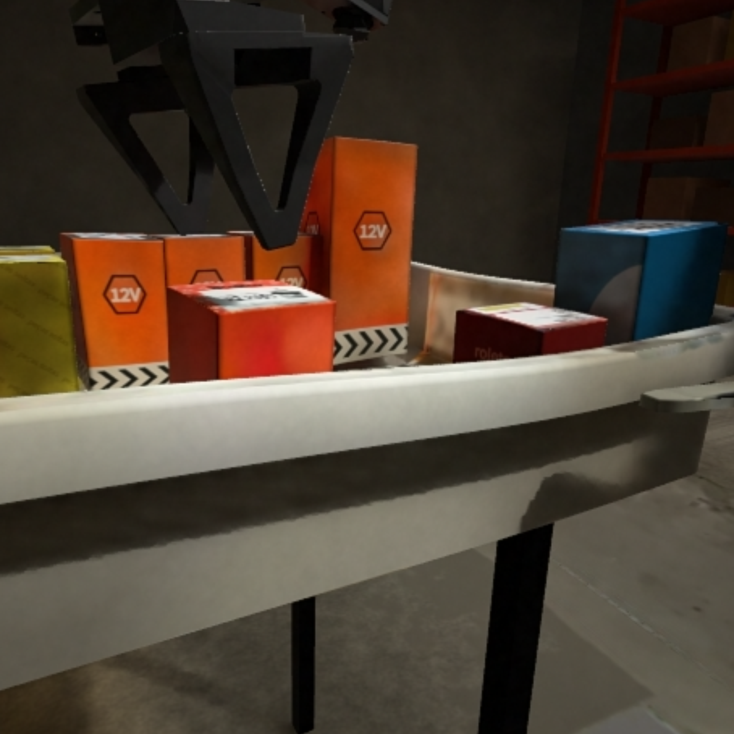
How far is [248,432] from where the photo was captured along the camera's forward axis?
17.8 centimetres

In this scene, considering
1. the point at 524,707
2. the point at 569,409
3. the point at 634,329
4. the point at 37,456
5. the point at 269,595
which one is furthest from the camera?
the point at 524,707

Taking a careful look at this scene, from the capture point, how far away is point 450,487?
247 mm

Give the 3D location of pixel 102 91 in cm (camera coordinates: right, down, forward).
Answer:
(-12.0, -12.5, 26.4)

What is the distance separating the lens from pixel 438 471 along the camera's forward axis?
24.1 cm

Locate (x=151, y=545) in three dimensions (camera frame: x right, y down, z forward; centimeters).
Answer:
(-6.9, 5.7, 18.8)

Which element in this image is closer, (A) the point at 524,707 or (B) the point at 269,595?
(B) the point at 269,595

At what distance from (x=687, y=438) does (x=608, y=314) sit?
0.271 feet

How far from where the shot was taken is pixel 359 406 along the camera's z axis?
0.195 metres

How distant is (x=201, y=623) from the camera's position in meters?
0.204

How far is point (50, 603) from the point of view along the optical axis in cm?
17.8

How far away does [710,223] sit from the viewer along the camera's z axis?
320mm

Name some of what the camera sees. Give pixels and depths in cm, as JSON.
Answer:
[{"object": "yellow box", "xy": [31, 324], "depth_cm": 35.2}]

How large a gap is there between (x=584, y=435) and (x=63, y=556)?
22.4 cm

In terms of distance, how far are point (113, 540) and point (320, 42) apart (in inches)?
7.08

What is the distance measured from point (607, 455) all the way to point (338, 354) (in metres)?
0.249

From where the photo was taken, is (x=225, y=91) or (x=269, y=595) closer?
(x=225, y=91)

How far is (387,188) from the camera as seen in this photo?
476 millimetres
